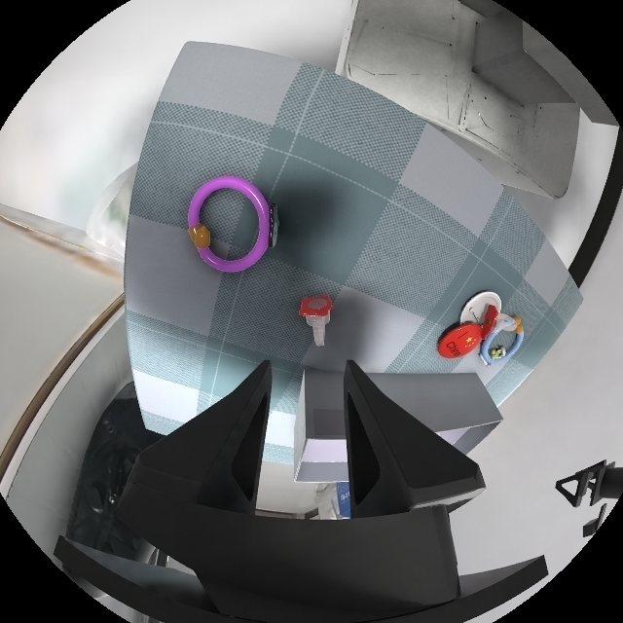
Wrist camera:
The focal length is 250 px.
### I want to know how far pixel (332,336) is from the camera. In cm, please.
About 18.5 cm

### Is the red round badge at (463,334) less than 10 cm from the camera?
No

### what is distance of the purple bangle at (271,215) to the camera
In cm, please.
About 12.1 cm

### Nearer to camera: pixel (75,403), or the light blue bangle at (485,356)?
The light blue bangle at (485,356)

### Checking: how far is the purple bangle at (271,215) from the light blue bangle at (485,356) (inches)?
About 8.9 in

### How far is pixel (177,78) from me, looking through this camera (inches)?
About 3.2 in

